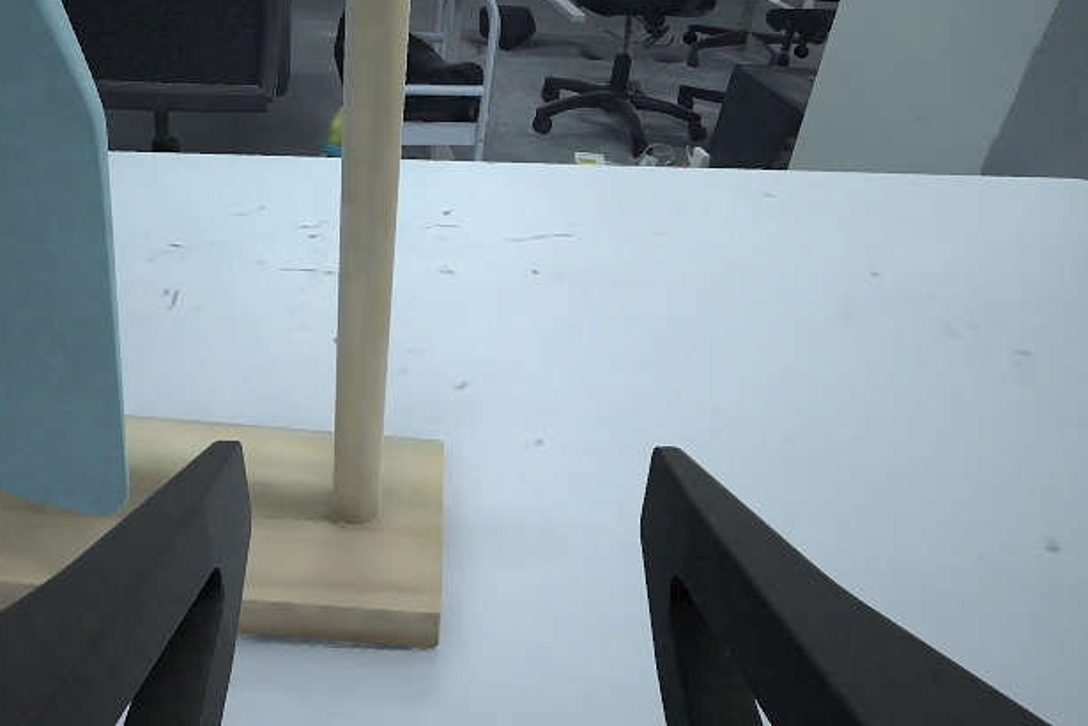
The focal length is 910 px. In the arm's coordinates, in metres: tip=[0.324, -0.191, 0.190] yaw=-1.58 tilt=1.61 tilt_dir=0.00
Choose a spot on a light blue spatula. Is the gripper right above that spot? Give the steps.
Light blue spatula: at (18, 64)
Spot straight below the gripper: below the image
Gap right in the image ≈ -0.099 m
Gap up in the image ≈ 0.118 m
Image right, in the arm's axes = (cos(yaw), sin(yaw)) = (cos(-1.58), sin(-1.58)) = (-0.009, -1.000)
Image up, in the arm's axes = (-sin(yaw), cos(yaw)) = (1.000, -0.009)
Move = gap right · image right + gap up · image up = -0.099 · (-0.009, -1.000) + 0.118 · (1.000, -0.009) = (0.119, 0.098) m
New position = tip + move = (0.324, -0.191) + (0.119, 0.098) = (0.443, -0.093) m
Distance to move = √(0.119² + 0.098²) = 0.154 m
Lined up (within 0.02 m)? 0.154 ≥ 0.02, so no
